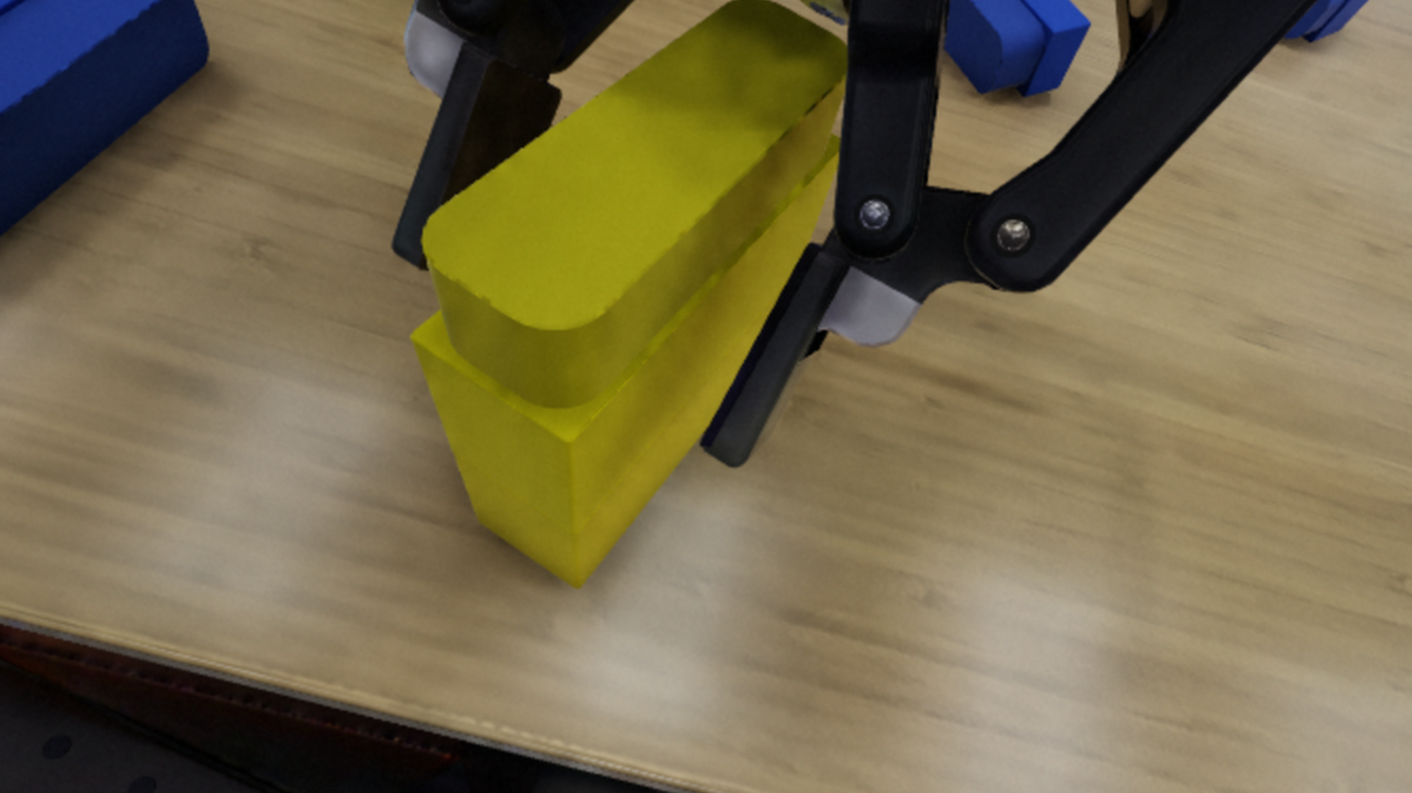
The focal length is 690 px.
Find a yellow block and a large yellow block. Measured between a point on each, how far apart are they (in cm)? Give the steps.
Yellow block: at (561, 392), depth ≈ 10.3 cm
Large yellow block: at (529, 525), depth ≈ 15.0 cm
Difference across the image ≈ 3.2 cm
Depth difference = 15.0 - 10.3 = 4.7 cm
Total distance = √(difference across the image² + depth difference²) = √(3.2² + 4.7²) = 5.7 cm
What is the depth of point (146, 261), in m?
0.190
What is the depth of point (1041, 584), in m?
0.196
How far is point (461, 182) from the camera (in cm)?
12.0
